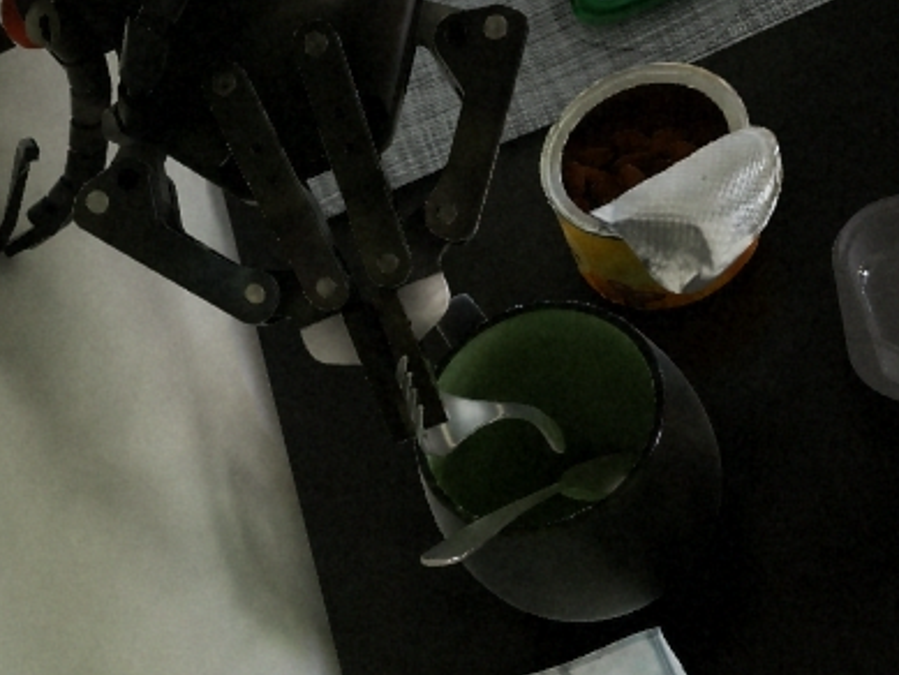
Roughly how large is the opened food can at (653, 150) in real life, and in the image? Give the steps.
Physical span ≈ 10.4 cm
Edges: (619, 71), (716, 293)
Span in pixels = sqrt((716 - 619)^2 + (293 - 71)^2) = 242 px
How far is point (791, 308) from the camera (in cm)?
49.2
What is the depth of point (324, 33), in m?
0.290
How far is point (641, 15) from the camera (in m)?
0.586
